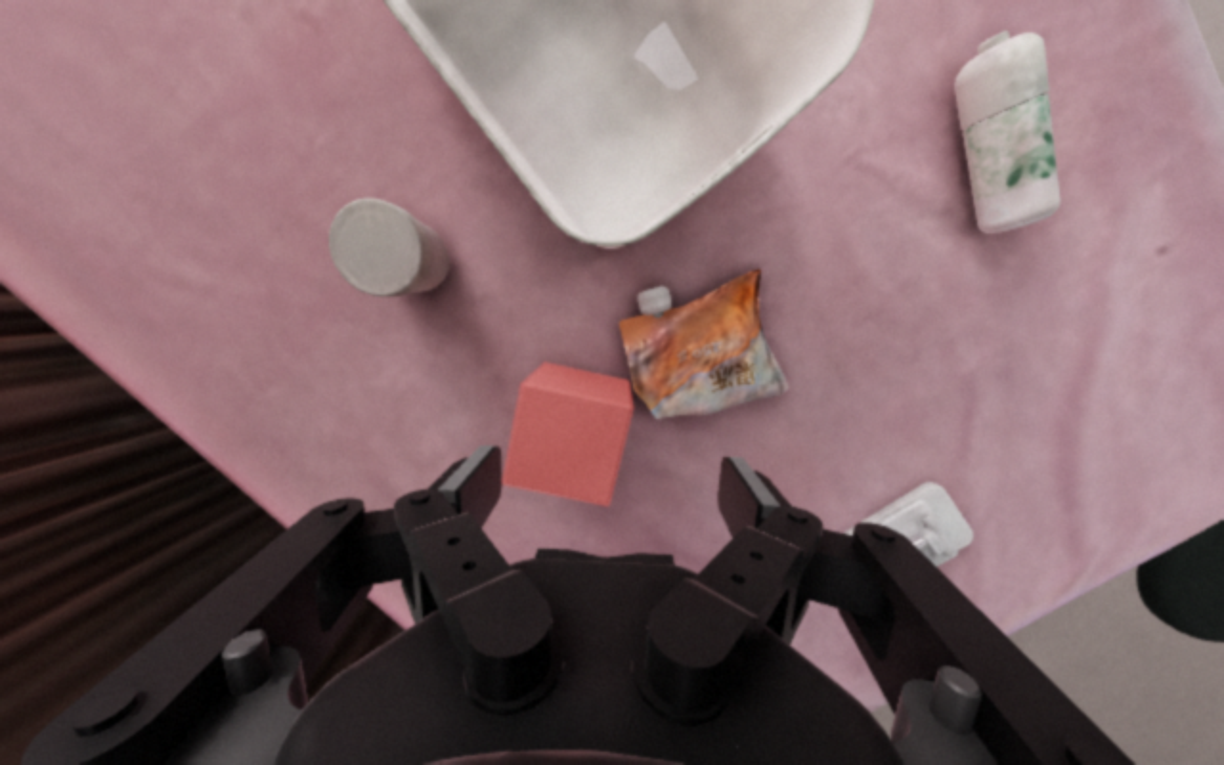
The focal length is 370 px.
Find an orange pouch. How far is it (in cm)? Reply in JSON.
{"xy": [685, 343], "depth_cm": 25.6}
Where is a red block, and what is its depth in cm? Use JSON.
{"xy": [567, 438], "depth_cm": 22.9}
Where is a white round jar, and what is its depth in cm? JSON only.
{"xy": [438, 276], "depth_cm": 26.2}
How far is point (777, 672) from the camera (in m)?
0.06
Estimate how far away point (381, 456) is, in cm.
31.0
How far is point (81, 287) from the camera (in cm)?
28.0
